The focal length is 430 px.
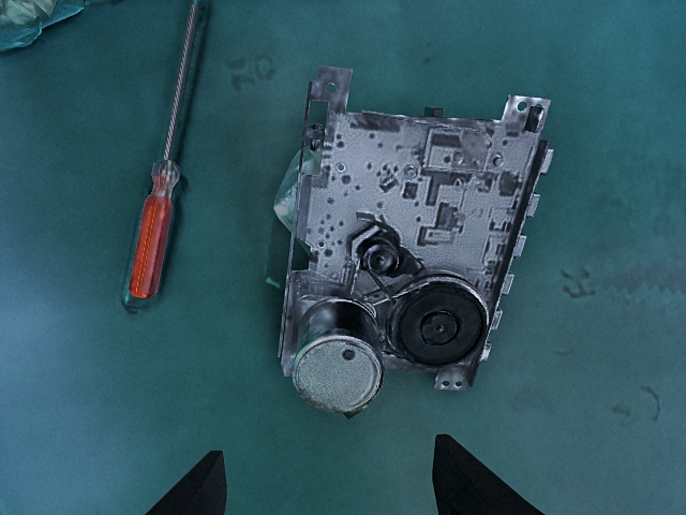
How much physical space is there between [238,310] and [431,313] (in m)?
0.08

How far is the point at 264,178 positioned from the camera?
0.19 metres

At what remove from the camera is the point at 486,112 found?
0.640ft

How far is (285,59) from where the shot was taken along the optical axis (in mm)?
188

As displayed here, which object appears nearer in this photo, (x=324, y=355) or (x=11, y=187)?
(x=324, y=355)

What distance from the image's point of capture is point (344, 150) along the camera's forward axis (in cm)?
15.2

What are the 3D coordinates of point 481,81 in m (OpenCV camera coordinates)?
(0.062, -0.079, 0.194)

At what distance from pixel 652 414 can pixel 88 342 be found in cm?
26.2

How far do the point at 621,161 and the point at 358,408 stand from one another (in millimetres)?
165

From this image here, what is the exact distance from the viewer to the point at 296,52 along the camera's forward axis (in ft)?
0.62

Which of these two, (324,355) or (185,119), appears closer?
(324,355)

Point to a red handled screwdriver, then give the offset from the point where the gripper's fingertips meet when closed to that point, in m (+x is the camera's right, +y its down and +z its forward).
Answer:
[153,239], offset (-0.074, -0.057, 0.072)

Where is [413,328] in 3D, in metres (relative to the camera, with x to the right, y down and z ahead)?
(0.028, 0.028, 0.169)

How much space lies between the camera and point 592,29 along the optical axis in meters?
0.20

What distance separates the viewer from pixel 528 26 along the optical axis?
0.639 feet

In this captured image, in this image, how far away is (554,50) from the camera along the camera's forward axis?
19.6cm

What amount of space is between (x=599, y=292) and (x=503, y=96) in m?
0.10
